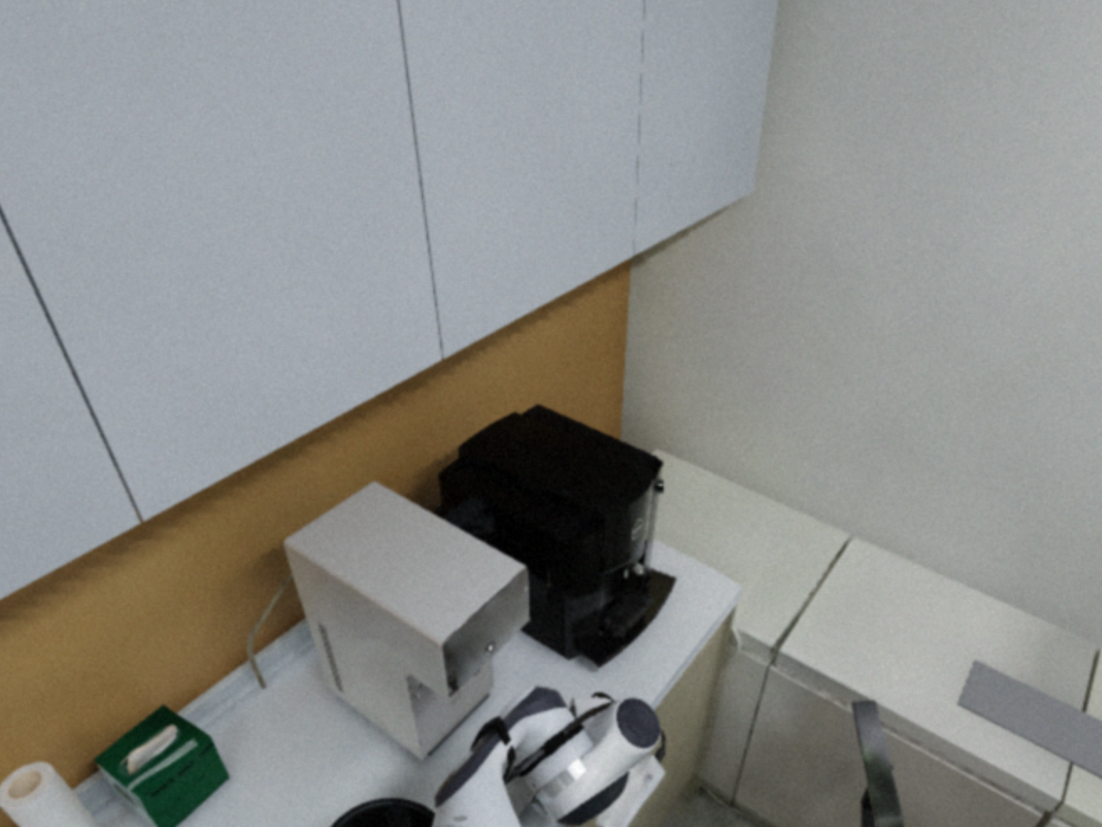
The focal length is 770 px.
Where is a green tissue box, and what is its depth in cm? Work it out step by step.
Position in the image: (173, 792)
Edge pixels: (124, 802), (205, 732)
Size in the image = √((205 − 124)² + (802 − 732)²) = 107 px
Physical size ≈ 16.5 cm
Distance = focal length × physical size ÷ size in the image = 770 × 16.5 ÷ 107 = 118.7 cm
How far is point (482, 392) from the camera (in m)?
1.662
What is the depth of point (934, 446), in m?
1.744
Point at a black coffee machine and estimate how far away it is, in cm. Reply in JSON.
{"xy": [560, 543], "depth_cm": 129.5}
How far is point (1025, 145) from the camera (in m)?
1.362
